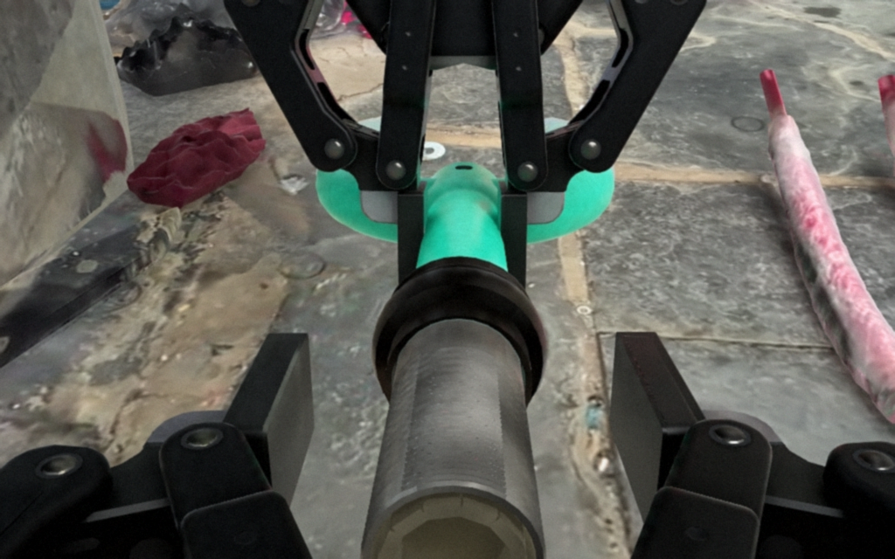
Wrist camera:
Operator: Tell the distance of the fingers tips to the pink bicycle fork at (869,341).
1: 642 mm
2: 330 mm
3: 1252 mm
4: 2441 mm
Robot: 2
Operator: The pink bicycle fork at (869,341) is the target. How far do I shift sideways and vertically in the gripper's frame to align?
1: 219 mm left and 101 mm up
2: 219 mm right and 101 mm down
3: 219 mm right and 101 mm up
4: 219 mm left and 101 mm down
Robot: 2
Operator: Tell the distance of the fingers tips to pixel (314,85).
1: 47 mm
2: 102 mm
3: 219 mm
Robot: 2
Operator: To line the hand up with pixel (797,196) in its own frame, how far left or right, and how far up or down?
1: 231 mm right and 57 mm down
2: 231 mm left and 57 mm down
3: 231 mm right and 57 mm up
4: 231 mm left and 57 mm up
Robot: 1
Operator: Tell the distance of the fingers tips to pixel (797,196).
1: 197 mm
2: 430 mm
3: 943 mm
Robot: 2
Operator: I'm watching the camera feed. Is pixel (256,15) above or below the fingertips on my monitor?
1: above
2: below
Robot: 1
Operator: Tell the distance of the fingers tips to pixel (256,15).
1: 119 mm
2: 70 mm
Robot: 1
